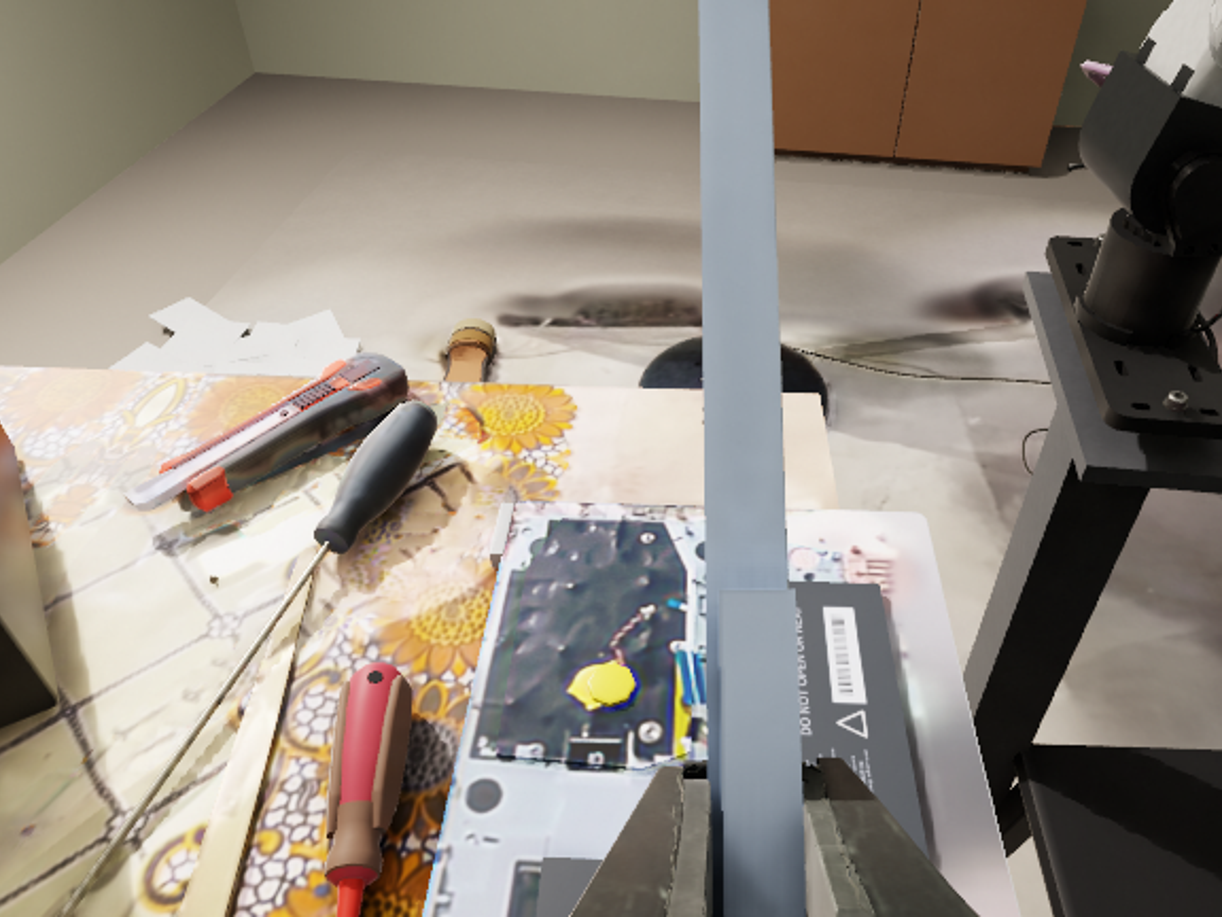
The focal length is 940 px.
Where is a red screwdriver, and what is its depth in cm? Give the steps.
Location: (370, 744)
Edges: (328, 785), (398, 794)
Apparent span = sqrt((398 - 328)**2 + (794 - 785)**2) = 71 px
Actual span ~ 2.6 cm
Depth = focal length * actual span / apparent span = 940 * 2.6 / 71 = 34.4 cm
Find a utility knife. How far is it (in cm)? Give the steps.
Location: (319, 404)
Edges: (137, 511), (398, 365)
Apparent span = sqrt((398 - 137)**2 + (511 - 365)**2) = 299 px
Actual span ~ 15.9 cm
Depth = focal length * actual span / apparent span = 940 * 15.9 / 299 = 50.0 cm
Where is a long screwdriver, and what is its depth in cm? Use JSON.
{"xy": [361, 499], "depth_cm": 47.3}
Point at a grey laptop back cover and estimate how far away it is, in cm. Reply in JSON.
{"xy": [752, 448], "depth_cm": 9.9}
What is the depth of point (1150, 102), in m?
0.47
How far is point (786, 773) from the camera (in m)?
0.08
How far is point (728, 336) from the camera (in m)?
0.10
